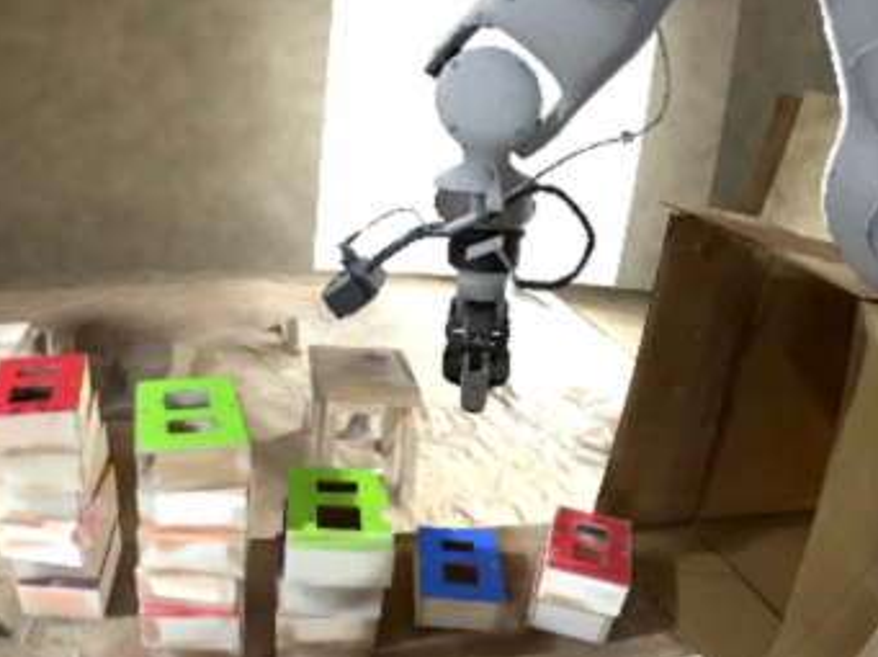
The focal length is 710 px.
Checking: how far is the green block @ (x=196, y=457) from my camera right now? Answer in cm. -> roughly 48.4 cm
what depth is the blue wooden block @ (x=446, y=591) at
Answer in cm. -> roughly 64.6 cm
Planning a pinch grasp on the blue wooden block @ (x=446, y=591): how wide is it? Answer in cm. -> roughly 8.5 cm
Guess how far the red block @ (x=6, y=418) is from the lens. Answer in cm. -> roughly 49.6 cm
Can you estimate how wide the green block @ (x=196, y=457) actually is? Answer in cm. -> roughly 8.1 cm
